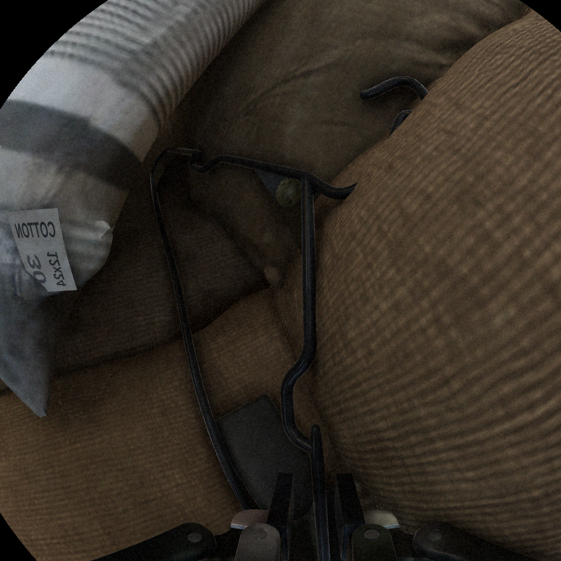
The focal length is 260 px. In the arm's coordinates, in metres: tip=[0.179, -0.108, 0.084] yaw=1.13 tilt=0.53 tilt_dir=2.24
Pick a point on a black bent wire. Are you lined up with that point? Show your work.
Black bent wire: pixel (310, 527)
Spot straight below the gripper: (295, 480)
Gap right in the picture: about 0.002 m
Gap up in the picture: about -0.026 m
Picture right, in the arm's axes = (cos(yaw), sin(yaw)) = (cos(1.13), sin(1.13)) = (0.427, 0.904)
Picture up, in the arm's axes = (-sin(yaw), cos(yaw)) = (-0.904, 0.427)
Move = gap right * picture right + gap up * picture up = 0.002 * (0.427, 0.904) + (-0.026) * (-0.904, 0.427) = (0.024, -0.009) m
Target = tip + move = (0.179, -0.108) + (0.024, -0.009) = (0.203, -0.117) m
Distance to move = sqrt(0.024^2 + (-0.009)^2) = 0.026 m
Lined up (within 0.02 m)? 0.026 >= 0.02, so no
